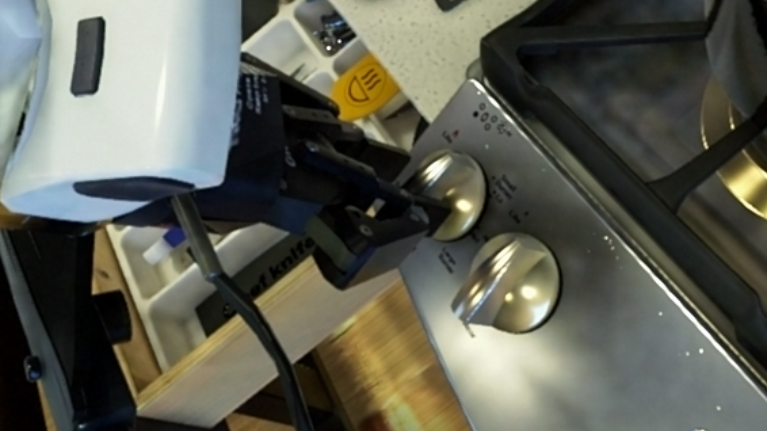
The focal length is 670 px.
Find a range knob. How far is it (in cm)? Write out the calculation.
Position in the image: (519, 294)
Opposite edges: (492, 327), (538, 238)
Apparent size = sqrt((538 - 492)^2 + (327 - 238)^2) = 100 px
Actual size: about 5.3 cm
Depth = focal length * actual size / apparent size = 670 * 5.3 / 100 = 35.5 cm
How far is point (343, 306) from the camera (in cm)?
58.1
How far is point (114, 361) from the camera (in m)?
0.240
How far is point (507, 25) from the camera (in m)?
0.384
